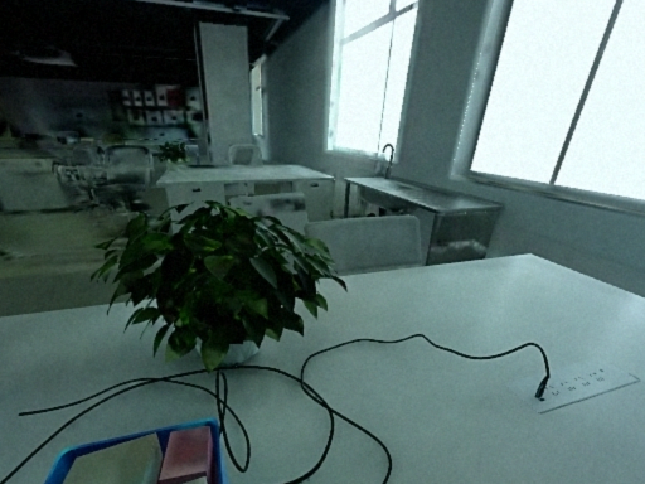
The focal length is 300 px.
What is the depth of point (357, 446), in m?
0.479
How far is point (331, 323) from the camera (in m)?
0.777
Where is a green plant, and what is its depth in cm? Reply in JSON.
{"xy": [253, 289], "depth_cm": 48.5}
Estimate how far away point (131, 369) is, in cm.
62.0
